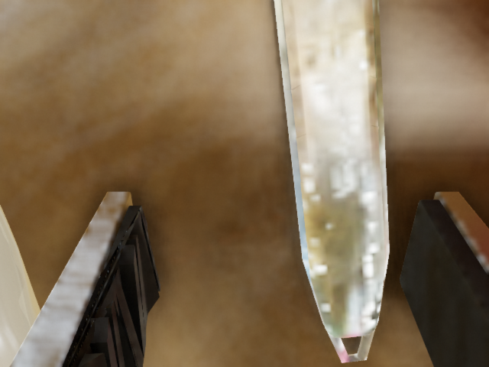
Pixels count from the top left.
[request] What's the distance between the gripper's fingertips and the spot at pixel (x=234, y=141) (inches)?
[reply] 0.8
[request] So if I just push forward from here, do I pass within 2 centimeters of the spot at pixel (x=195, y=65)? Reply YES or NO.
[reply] NO
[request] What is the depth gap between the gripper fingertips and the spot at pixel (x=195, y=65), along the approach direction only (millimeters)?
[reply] 17
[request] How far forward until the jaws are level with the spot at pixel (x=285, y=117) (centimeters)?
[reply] 1.5
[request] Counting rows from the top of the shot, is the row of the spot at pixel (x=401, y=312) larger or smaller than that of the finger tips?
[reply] larger
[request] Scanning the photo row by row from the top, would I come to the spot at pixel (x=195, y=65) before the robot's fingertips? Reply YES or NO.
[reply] YES
